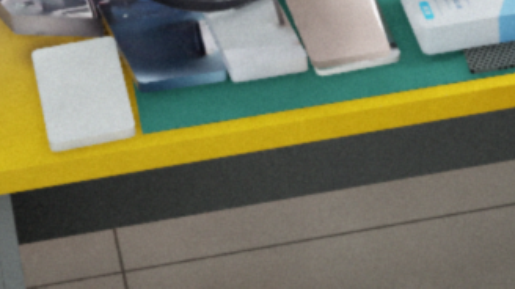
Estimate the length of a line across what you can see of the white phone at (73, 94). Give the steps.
True span ~ 7.5 cm
Endpoints: (41, 101), (125, 85)
Apparent span = sqrt((125 - 41)**2 + (101 - 85)**2) = 86 px
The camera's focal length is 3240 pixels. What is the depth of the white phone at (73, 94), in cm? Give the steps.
Depth = focal length * true span / apparent span = 3240 * 7.5 / 86 = 282.6 cm
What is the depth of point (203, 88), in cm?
283.8
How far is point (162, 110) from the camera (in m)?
2.81
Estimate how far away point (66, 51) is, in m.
2.89
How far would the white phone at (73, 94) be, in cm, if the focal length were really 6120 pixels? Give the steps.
Depth = focal length * true span / apparent span = 6120 * 7.5 / 86 = 533.7 cm
